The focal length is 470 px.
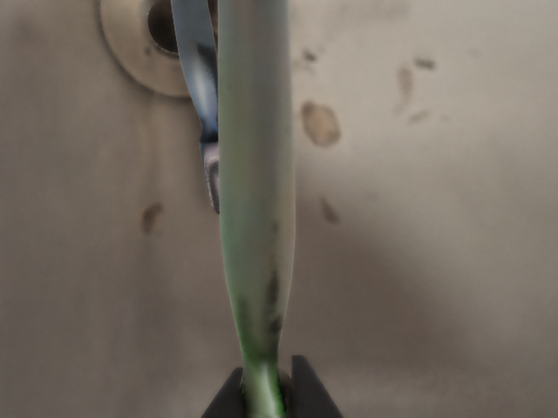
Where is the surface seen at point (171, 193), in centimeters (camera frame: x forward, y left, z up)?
(22.7, 5.2, 0.7)

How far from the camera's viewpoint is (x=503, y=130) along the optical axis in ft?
0.549

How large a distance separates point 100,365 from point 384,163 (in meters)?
0.160

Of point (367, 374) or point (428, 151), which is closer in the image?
point (428, 151)

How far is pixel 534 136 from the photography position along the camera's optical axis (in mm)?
162

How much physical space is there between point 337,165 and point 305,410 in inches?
5.38

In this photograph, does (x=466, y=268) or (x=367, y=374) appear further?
(x=367, y=374)

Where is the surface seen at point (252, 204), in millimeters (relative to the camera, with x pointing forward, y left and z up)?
(77, 4, 1)

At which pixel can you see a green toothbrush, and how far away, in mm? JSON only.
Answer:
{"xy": [247, 131], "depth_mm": 73}

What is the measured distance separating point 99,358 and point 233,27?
0.644ft

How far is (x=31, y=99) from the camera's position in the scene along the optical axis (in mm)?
181

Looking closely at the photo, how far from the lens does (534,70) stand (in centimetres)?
15.4

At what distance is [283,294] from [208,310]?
0.162 meters

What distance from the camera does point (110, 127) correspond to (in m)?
0.210

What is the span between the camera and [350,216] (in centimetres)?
21.2

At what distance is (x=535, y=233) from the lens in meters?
0.172

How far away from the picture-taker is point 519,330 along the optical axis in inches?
7.16
